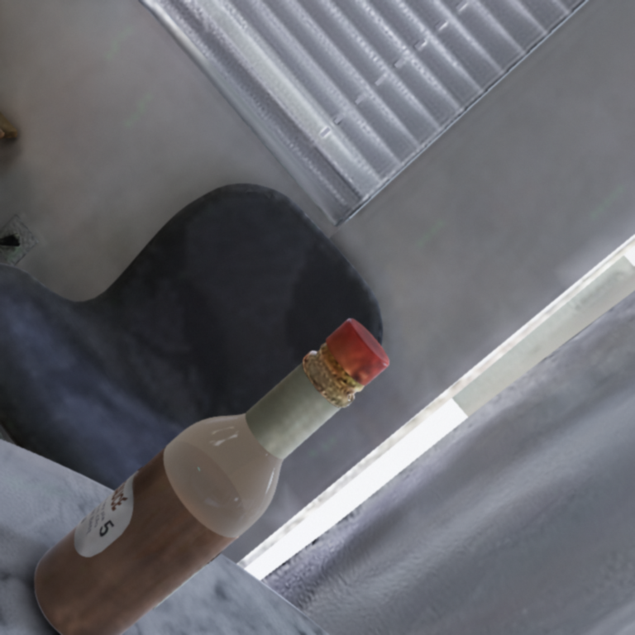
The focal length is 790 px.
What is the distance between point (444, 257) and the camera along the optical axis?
4.624ft

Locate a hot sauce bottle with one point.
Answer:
[183, 523]

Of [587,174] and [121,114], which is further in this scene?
[121,114]

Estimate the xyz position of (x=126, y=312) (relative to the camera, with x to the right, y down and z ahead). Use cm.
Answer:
(-32.0, -0.9, 133.0)

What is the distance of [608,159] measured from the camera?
4.386 feet

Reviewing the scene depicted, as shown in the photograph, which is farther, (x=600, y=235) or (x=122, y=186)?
(x=122, y=186)

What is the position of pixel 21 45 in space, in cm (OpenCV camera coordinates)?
(-59.8, -54.9, 160.0)

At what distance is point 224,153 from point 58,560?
49.03 inches

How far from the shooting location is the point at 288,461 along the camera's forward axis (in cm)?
149.5

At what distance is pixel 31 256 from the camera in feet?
5.290

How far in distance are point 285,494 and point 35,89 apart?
0.949 m

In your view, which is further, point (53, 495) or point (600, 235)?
point (600, 235)

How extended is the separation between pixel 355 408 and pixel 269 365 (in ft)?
0.708

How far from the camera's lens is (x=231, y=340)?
1.338m

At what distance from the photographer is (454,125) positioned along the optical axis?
139.7cm

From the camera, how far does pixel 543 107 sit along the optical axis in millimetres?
1359

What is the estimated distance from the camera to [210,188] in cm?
151.3

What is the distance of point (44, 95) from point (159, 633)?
1433mm
